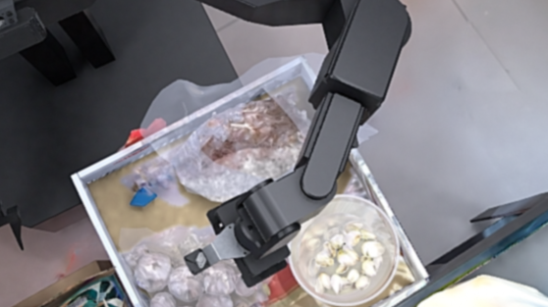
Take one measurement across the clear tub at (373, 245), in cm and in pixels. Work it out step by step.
Physical span ~ 16.6 cm
Edges: (304, 289), (388, 218)
Apparent span = sqrt((388 - 304)**2 + (289 - 218)**2) = 110 px
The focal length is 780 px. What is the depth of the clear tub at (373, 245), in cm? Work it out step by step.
Depth = focal length * physical span / apparent span = 780 * 16.6 / 110 = 117.7 cm
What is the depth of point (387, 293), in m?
1.26
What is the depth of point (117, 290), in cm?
117.1
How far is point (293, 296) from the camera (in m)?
1.25
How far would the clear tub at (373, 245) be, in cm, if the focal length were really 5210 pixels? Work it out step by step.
Depth = focal length * physical span / apparent span = 5210 * 16.6 / 110 = 786.2 cm
